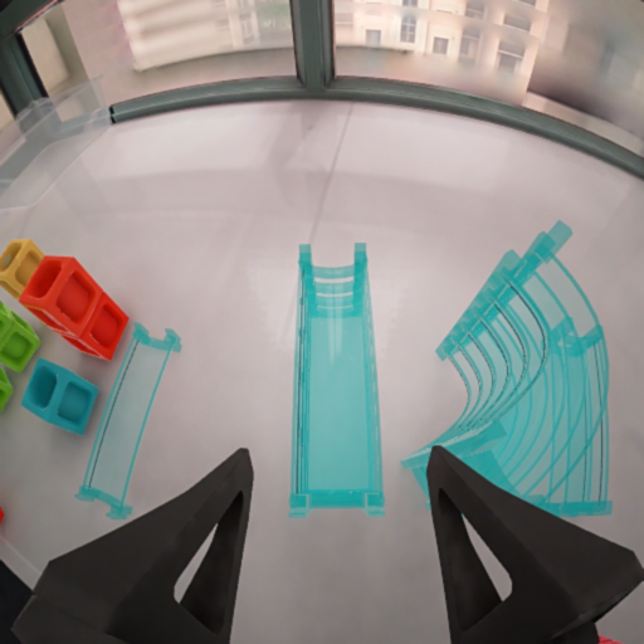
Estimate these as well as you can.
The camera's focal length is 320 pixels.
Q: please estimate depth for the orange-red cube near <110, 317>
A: 23.6 cm
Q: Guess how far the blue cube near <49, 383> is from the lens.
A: 19.8 cm
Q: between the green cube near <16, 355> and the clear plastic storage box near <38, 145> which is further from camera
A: The clear plastic storage box
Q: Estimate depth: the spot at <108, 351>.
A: 23.2 cm
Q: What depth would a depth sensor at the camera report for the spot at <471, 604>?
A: 6.1 cm
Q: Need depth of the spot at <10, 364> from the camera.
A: 21.7 cm
